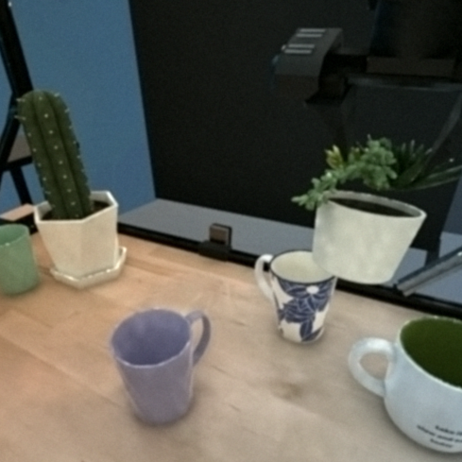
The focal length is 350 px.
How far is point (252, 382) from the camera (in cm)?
42.5
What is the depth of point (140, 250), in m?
0.718
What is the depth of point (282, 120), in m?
2.077
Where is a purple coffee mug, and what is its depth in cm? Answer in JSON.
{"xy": [145, 342], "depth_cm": 41.1}
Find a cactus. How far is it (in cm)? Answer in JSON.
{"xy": [87, 213], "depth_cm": 59.1}
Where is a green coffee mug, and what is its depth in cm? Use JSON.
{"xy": [9, 275], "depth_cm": 58.3}
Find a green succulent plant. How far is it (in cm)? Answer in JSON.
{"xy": [362, 252], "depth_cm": 34.5}
